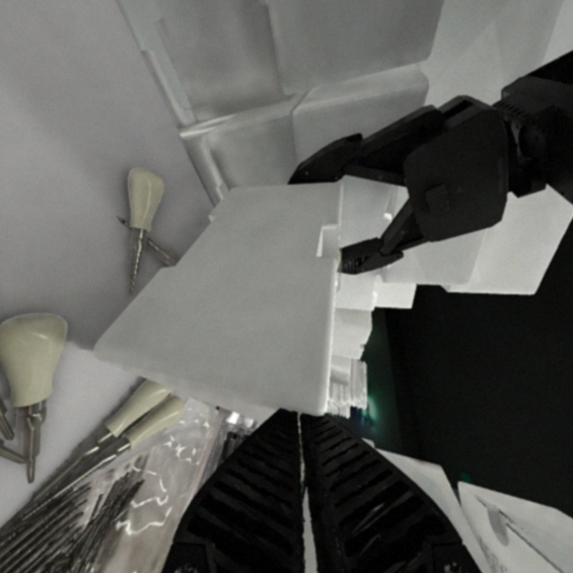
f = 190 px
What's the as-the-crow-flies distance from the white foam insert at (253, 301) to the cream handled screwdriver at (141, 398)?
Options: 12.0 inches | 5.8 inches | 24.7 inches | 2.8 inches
5.8 inches
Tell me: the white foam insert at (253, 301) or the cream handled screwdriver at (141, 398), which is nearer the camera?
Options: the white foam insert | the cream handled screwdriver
the white foam insert
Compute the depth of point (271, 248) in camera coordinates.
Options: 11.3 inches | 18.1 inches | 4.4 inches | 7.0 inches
4.4 inches
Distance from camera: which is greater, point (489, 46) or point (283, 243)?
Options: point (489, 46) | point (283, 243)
point (489, 46)
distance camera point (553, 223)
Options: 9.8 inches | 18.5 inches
9.8 inches
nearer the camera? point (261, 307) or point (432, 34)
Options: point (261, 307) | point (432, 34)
point (261, 307)
